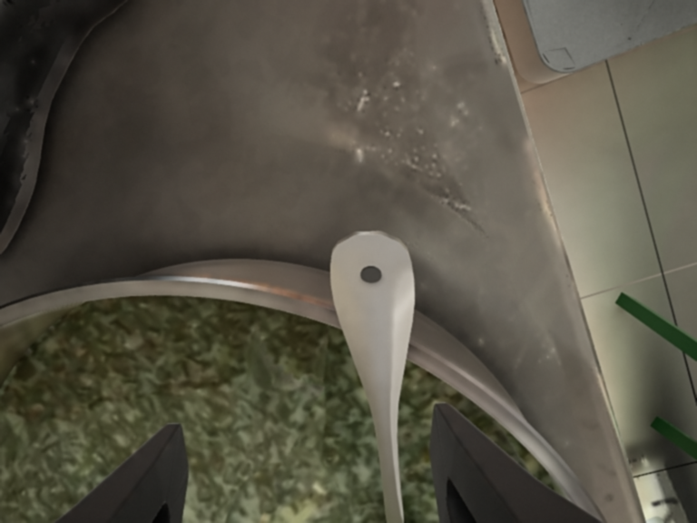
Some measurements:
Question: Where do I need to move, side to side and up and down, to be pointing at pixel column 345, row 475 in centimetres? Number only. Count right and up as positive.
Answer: [+1.4, -17.8]

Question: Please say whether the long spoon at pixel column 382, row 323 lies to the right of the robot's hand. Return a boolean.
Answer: True

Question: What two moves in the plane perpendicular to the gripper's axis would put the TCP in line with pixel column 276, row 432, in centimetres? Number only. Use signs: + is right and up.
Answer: [-2.6, -15.4]

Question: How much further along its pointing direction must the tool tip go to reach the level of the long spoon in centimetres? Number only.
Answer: 7.5

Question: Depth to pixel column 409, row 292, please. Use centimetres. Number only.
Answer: 18.2

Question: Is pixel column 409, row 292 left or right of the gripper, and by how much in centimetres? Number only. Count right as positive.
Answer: +3.3

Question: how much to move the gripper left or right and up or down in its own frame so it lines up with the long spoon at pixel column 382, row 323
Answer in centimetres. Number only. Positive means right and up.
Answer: [+2.4, -2.3]

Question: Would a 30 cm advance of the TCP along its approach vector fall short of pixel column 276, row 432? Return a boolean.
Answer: False

